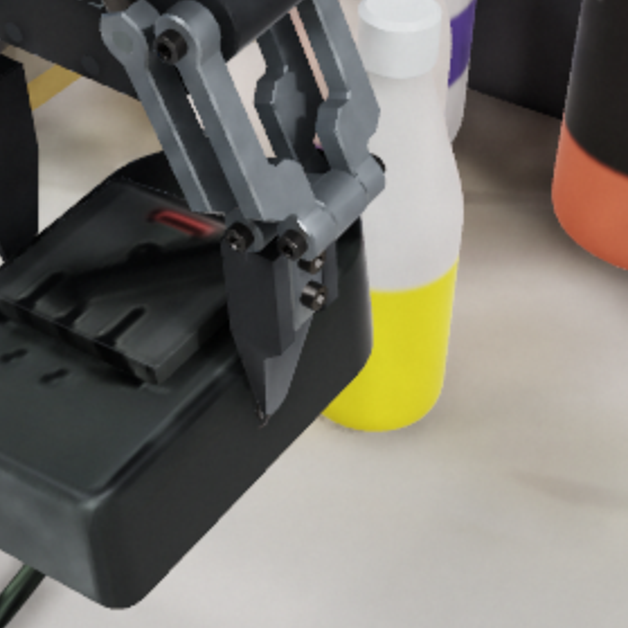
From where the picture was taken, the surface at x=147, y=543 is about 313 mm away.
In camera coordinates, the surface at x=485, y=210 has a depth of 608 mm.
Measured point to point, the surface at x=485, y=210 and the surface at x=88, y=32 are 358 mm apart.
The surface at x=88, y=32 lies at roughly 267 mm from the camera.
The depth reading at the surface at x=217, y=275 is 329 mm.
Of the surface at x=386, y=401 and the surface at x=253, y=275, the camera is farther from the surface at x=386, y=401.
